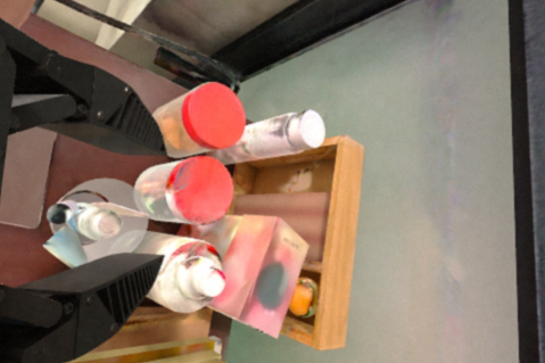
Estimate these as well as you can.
Along the gripper's pointing direction, would the brown beige book at [134, 353] lie beyond a 6.1 cm advance? Yes or no? Answer: yes
What's the straight-line gap from fingertip to pixel [541, 255]? Answer: around 26.3 cm
What direction, left or right, puts the gripper in line with the brown beige book at [134, 353]? Answer: left
